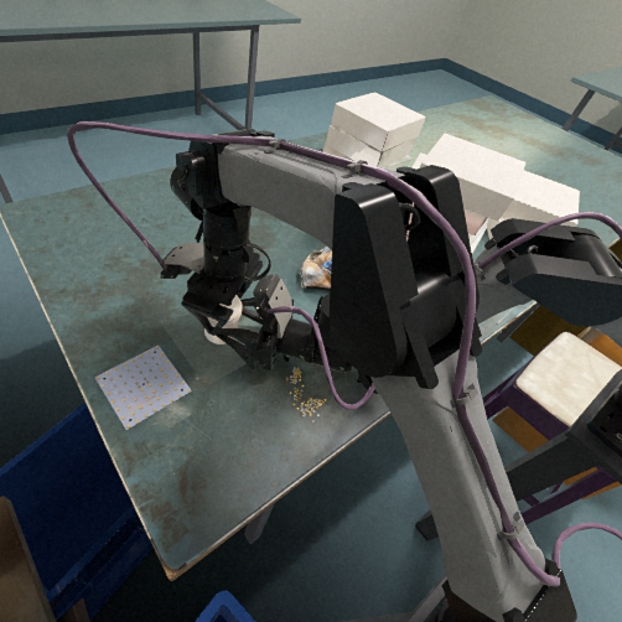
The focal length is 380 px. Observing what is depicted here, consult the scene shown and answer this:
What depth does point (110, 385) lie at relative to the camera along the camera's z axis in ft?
1.735

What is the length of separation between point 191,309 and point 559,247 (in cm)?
44.0

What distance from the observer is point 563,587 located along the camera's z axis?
1.018 feet

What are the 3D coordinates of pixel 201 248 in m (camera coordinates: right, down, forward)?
(-0.158, -0.090, 0.532)

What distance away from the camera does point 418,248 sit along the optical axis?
303 mm

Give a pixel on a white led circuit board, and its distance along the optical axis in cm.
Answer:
[128, 387], 53.3 cm

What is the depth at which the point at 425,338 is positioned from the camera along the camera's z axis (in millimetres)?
263

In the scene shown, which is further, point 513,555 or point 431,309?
point 513,555

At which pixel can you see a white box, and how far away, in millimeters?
(335,138), 995 millimeters

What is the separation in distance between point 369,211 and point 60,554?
124.1 centimetres

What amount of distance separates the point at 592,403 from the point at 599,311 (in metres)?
0.329

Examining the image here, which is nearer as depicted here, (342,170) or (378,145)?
(342,170)

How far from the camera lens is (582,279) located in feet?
1.283

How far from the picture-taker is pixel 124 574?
0.970 meters

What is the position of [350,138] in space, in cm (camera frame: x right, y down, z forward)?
(9.2, -43.3, 96.9)

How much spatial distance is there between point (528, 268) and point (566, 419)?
71.8 centimetres

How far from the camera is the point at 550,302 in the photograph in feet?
1.367

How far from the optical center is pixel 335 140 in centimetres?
99.9

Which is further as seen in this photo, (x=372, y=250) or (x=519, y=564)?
(x=519, y=564)
